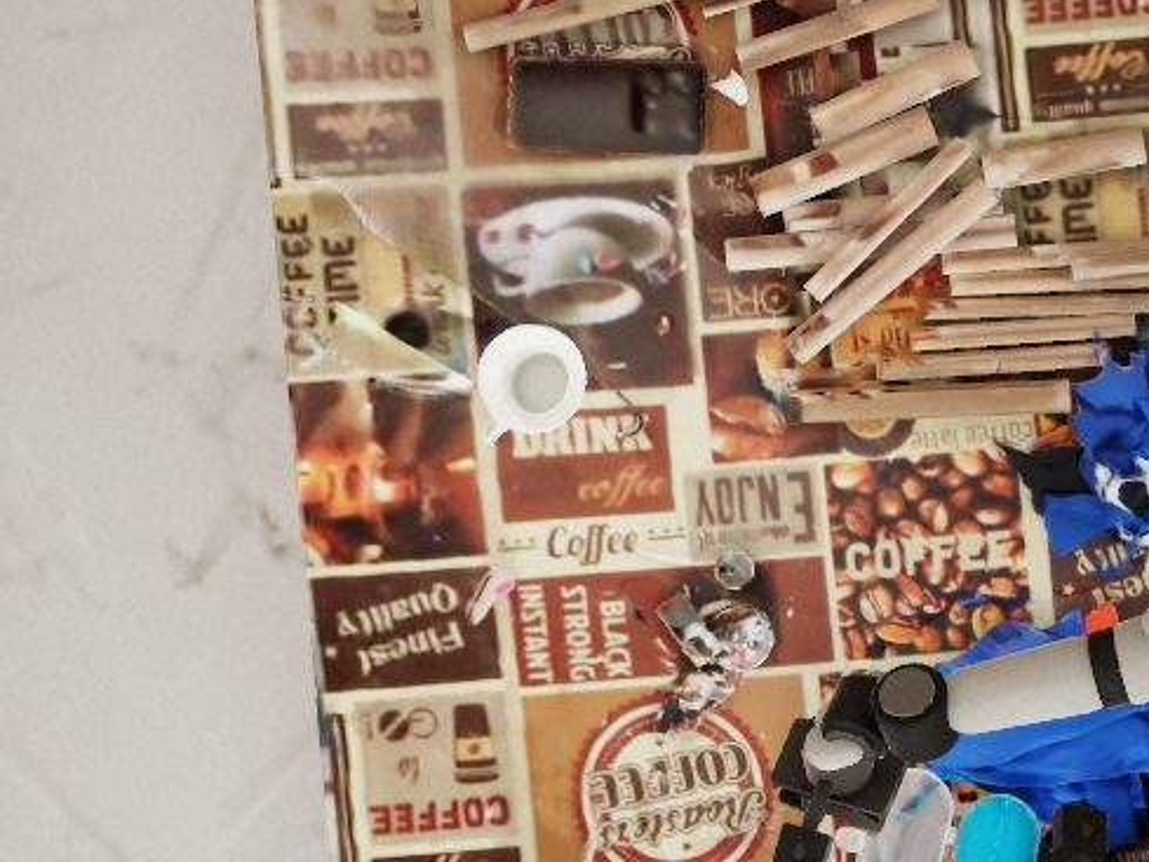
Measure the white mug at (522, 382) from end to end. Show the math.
Real size ≈ 9.1 cm
Edge pixels: (477, 385), (584, 380)
Size in the image = sqrt((584 - 477)^2 + (385 - 380)^2) = 107 px
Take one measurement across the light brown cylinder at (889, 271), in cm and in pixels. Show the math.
Real size ≈ 22.4 cm
Edge pixels: (792, 353), (991, 187)
Size in the image = sqrt((991 - 792)^2 + (353 - 187)^2) = 259 px
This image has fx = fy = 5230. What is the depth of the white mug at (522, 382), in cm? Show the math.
Distance from the camera = focal length * real size / size in the image = 5230 * 9.1 / 107 = 444.8 cm
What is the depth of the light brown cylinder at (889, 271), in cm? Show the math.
Distance from the camera = focal length * real size / size in the image = 5230 * 22.4 / 259 = 452.3 cm
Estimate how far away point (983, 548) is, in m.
4.51
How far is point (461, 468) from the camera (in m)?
4.54
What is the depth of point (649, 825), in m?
4.51
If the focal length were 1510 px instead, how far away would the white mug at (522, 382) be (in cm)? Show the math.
Distance from the camera = focal length * real size / size in the image = 1510 * 9.1 / 107 = 128.4 cm
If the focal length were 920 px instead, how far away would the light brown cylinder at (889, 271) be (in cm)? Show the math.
Distance from the camera = focal length * real size / size in the image = 920 * 22.4 / 259 = 79.6 cm
